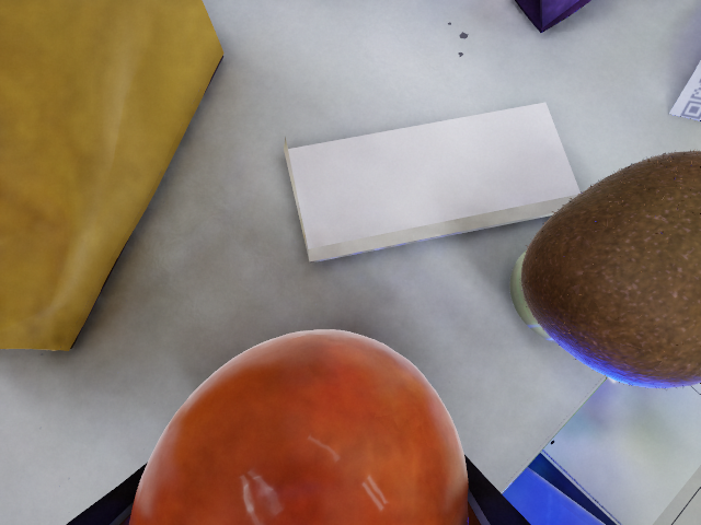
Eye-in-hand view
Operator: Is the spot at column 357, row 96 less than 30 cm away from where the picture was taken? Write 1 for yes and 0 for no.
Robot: 1
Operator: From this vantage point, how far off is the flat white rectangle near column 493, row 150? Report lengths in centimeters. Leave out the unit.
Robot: 15.3
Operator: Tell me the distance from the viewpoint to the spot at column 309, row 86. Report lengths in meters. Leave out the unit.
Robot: 0.165
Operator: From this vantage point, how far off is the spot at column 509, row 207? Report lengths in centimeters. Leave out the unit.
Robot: 14.7
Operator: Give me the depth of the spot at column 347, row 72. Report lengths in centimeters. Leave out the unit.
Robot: 16.6
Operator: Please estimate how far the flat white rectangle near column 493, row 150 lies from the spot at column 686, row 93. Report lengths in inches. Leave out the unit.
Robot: 3.8
